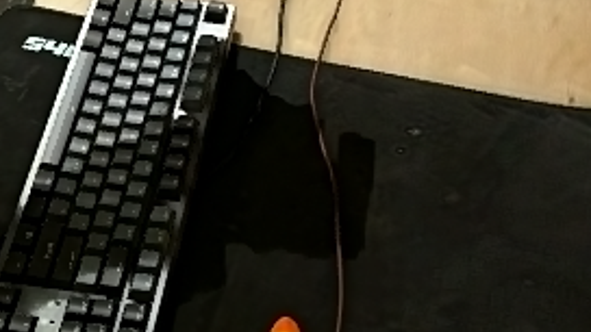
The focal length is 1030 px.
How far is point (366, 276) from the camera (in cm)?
84.0
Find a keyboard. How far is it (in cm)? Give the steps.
Location: (116, 226)
Endpoints: (30, 171), (188, 210)
Apparent size = √((188 - 30)² + (210 - 171)²) = 163 px
Real size ≈ 13.5 cm
Depth = focal length × real size / apparent size = 1030 × 13.5 / 163 = 85.3 cm
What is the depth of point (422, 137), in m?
0.922
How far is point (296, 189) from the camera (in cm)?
87.8
